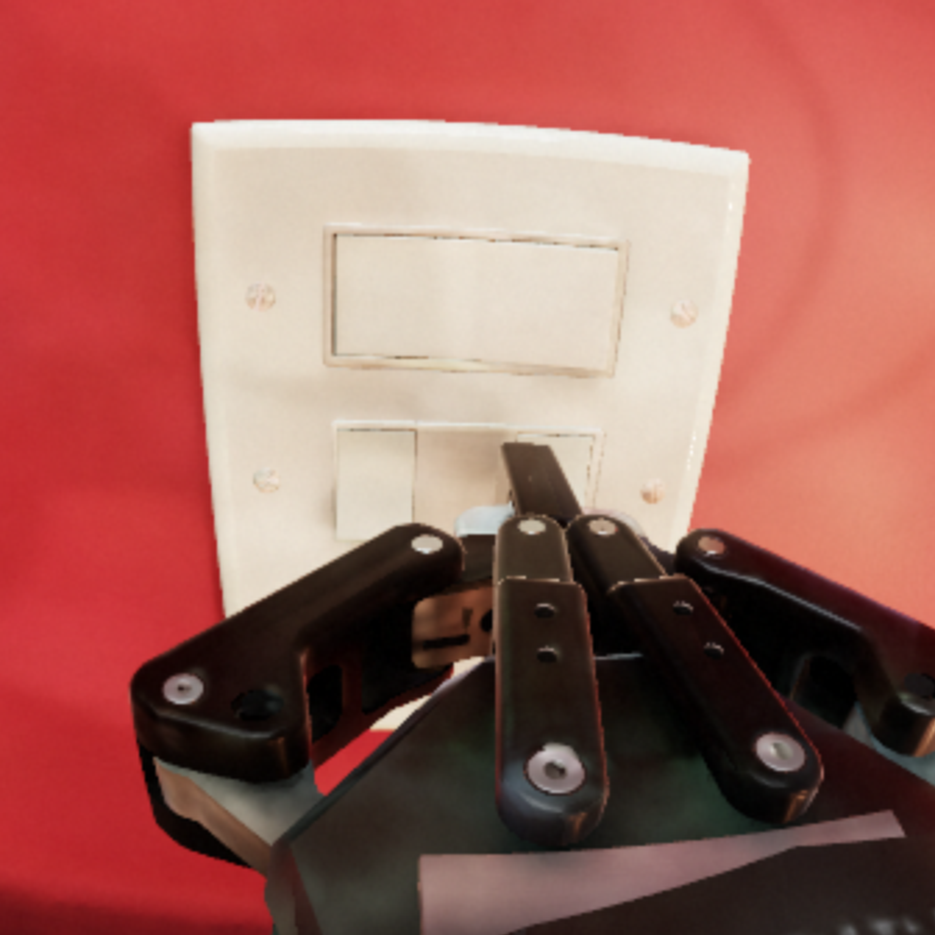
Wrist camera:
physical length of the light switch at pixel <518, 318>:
0.060 meters
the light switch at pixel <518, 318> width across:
0.026 meters
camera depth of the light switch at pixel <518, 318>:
0.163 meters
